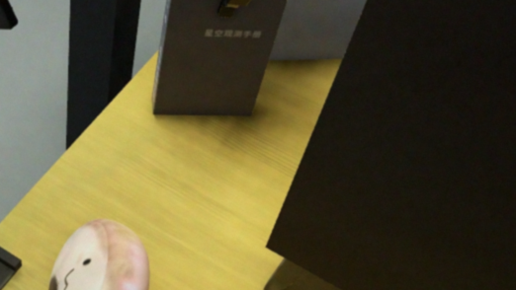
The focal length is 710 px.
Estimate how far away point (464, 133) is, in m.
0.62
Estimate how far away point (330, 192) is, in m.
0.75
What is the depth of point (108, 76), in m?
1.64
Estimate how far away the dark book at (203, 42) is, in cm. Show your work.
Real span ≈ 16.7 cm
Edges: (161, 36), (270, 53)
Span in pixels = √((270 − 161)² + (53 − 36)²) = 110 px
Distance = focal length × real span / span in pixels = 710 × 16.7 / 110 = 107.8 cm
